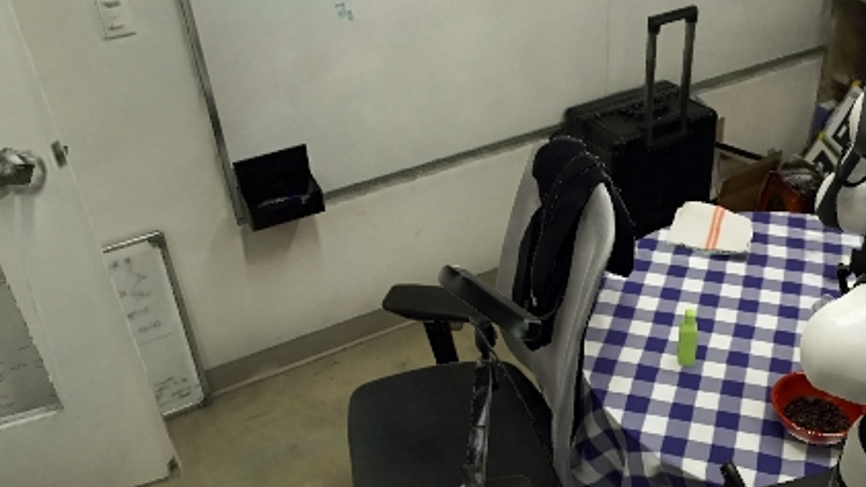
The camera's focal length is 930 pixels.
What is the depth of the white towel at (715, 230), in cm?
211.6
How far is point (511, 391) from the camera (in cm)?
207.8
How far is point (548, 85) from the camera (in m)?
2.857
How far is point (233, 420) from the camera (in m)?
2.753
